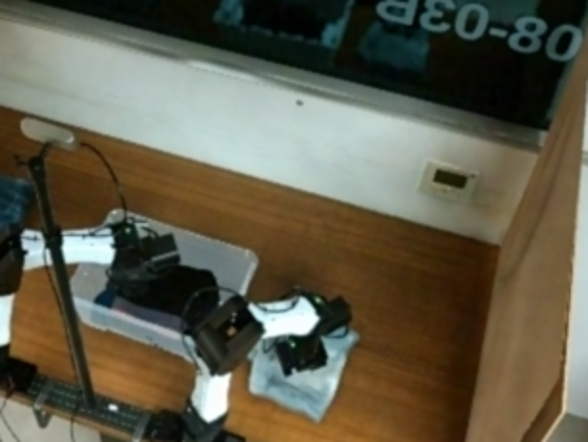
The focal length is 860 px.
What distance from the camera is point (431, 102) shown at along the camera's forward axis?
2064 millimetres

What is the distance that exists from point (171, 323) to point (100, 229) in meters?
0.392

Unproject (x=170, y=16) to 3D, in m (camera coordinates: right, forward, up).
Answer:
(-0.305, 2.070, 0.505)

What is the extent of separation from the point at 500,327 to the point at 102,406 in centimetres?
89.0

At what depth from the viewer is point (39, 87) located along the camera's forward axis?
2.340 meters

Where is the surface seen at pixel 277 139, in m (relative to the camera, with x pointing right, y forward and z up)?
(-0.044, 2.237, 0.215)

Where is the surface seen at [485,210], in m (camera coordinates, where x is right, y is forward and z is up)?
(0.482, 2.231, 0.030)

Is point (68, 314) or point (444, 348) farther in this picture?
point (444, 348)

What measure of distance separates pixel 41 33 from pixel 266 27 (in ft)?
2.003

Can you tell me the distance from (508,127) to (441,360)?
1.873ft

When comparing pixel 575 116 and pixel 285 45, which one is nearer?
pixel 575 116

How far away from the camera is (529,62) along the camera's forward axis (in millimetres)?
1898

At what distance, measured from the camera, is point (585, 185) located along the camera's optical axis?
2074mm

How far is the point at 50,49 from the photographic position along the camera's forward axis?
220.2cm

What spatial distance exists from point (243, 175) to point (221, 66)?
386 millimetres

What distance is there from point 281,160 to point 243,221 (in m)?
0.194

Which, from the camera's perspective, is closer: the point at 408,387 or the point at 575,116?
the point at 575,116

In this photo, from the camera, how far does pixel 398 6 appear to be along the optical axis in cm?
186.7

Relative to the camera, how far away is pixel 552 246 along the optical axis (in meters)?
1.521

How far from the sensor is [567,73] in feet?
6.218

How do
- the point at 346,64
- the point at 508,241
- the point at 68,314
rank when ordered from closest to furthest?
1. the point at 68,314
2. the point at 346,64
3. the point at 508,241

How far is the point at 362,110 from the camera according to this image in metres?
2.072

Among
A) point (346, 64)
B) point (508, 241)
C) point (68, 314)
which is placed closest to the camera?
point (68, 314)
